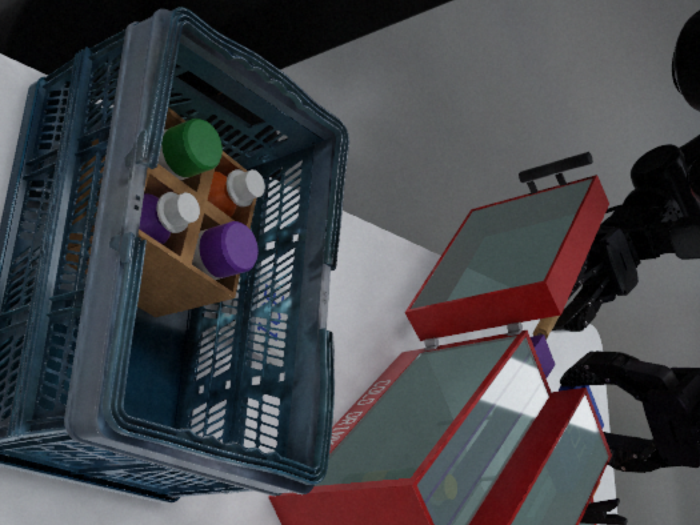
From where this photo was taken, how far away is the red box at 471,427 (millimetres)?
871
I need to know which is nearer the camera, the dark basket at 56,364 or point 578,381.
dark basket at 56,364
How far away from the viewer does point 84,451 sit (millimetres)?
634
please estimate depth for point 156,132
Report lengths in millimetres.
621
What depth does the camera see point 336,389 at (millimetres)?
985
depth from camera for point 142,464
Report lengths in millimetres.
652
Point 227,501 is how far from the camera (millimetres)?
828
